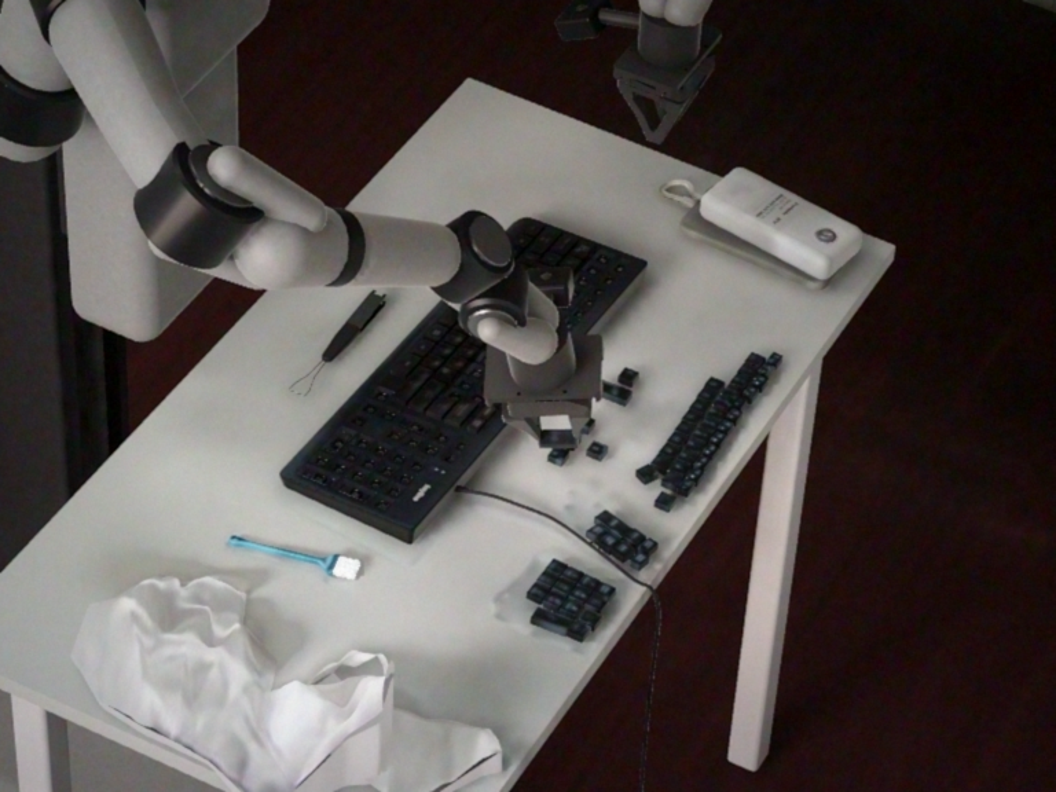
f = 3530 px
The Euclidean distance from the black keyboard near (385, 472) to the gray slab near (714, 234) measures 0.5 m.
The vector from the white power bank near (765, 201) to the crumpled white sheet near (345, 718) has a length of 0.8 m.
The nearer to the camera, of the gray slab and the crumpled white sheet, is the crumpled white sheet.
